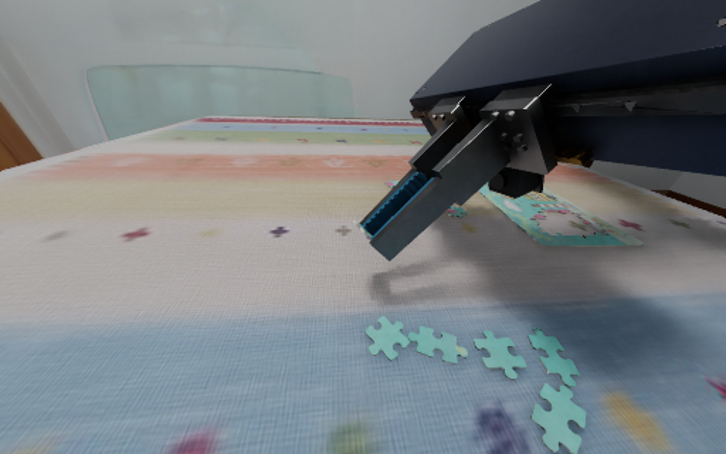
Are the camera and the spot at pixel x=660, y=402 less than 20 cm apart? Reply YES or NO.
YES
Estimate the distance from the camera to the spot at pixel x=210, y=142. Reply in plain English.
Around 44.0 cm.
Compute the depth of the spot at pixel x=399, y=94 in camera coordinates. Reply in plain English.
Depth: 141.5 cm.
